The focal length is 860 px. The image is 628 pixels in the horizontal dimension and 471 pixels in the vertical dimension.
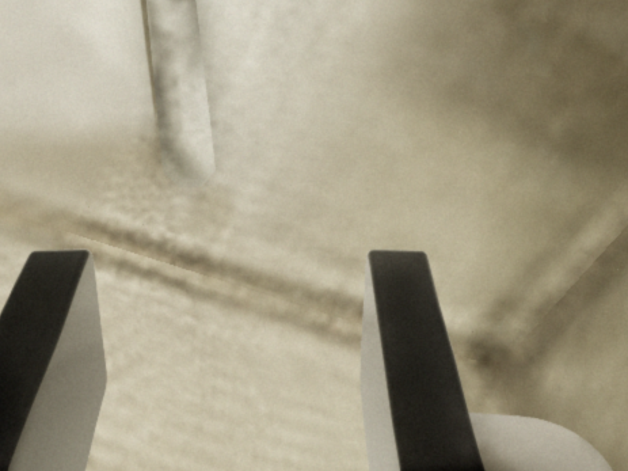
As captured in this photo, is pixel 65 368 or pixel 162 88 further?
pixel 162 88

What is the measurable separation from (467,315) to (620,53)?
9.1 centimetres

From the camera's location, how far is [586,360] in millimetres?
237

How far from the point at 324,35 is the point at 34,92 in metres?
0.071

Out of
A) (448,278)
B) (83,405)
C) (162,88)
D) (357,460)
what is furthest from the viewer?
(448,278)

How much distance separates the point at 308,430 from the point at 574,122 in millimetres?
102

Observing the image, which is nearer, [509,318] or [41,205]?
[41,205]

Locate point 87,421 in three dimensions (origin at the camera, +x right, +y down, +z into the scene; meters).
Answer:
(-0.027, 0.022, 0.100)

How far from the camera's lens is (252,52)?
0.200 metres

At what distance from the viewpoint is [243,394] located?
219mm

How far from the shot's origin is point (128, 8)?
19.2 cm

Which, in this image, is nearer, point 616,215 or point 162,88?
point 162,88

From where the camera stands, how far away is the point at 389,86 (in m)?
0.208

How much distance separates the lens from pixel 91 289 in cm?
10.2

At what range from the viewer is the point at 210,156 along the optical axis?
0.698ft

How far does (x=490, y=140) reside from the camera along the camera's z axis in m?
0.219

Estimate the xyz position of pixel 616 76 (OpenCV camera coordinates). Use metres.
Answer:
(0.073, -0.038, 0.208)

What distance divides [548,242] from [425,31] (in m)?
0.076

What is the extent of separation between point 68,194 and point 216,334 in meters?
0.054

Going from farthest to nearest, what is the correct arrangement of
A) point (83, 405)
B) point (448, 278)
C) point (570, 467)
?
point (448, 278), point (83, 405), point (570, 467)

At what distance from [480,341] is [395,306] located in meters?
0.183

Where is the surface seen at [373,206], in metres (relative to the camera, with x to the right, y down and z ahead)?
(0.016, -0.008, 0.232)

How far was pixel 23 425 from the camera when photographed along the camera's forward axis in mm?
76
